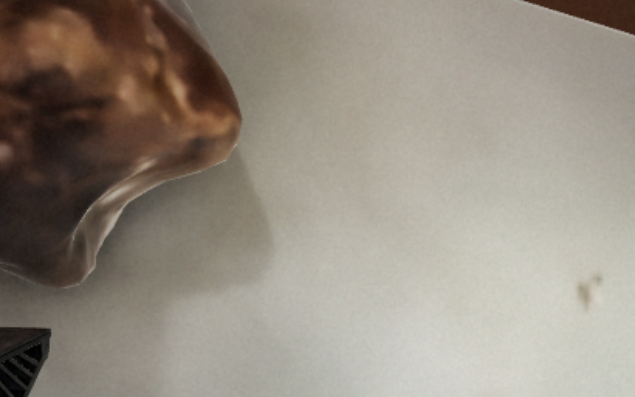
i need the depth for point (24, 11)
20.0 cm.
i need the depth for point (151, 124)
21.3 cm.
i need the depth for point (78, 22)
20.2 cm.
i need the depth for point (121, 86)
20.8 cm.
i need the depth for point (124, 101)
20.8 cm.
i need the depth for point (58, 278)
22.8 cm.
